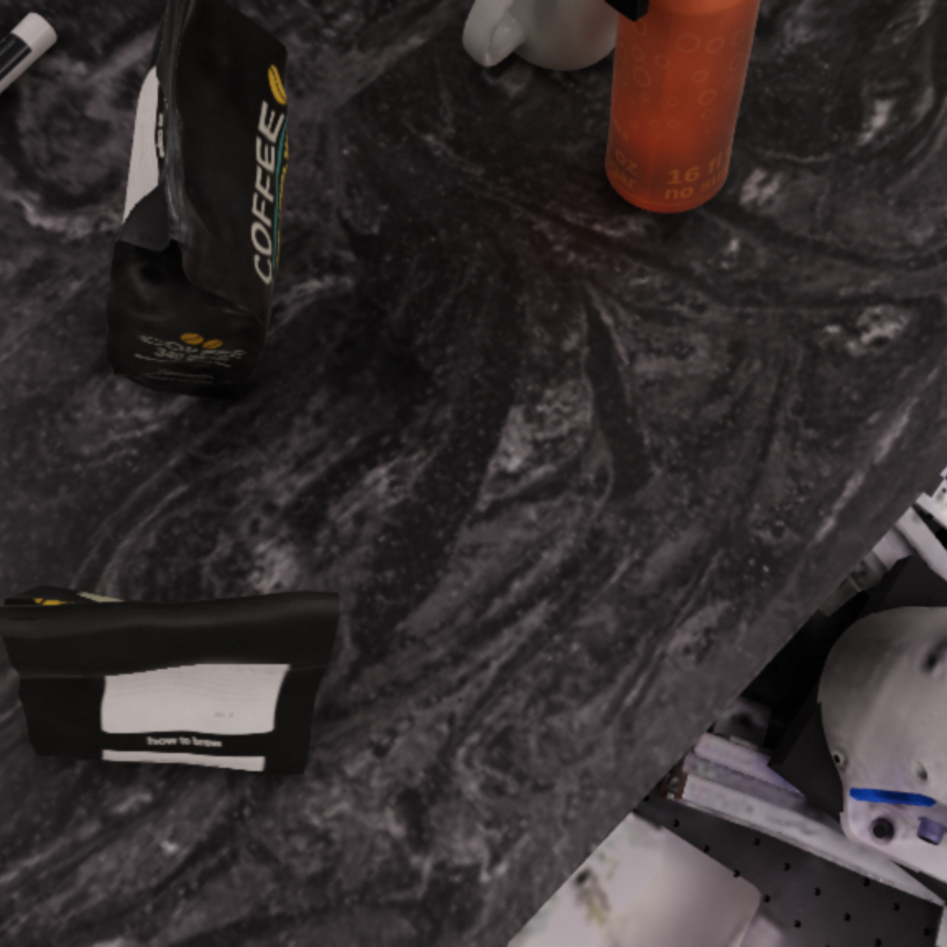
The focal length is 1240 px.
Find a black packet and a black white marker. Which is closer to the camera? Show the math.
Black packet: pixel (232, 684), depth ~ 51.6 cm
Black white marker: pixel (5, 63), depth ~ 63.3 cm
Comparison: 51.6 < 63.3
Answer: black packet
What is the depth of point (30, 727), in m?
0.534
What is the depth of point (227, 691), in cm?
51.9
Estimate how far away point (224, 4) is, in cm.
49.8
